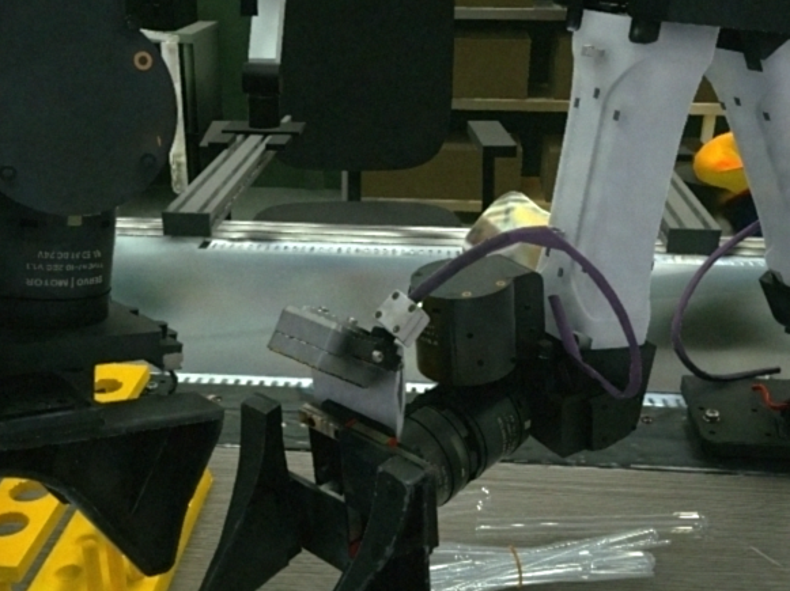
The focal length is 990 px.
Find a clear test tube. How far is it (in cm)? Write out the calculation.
Location: (593, 526)
Opposite edges: (476, 527), (708, 521)
Size in pixels = √((708 − 476)² + (527 − 521)²) = 232 px
True size ≈ 15.2 cm
Distance = focal length × true size ÷ size in pixels = 990 × 15.2 ÷ 232 = 64.9 cm
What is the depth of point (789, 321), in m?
0.70
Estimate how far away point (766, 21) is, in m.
0.50
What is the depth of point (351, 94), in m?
2.32
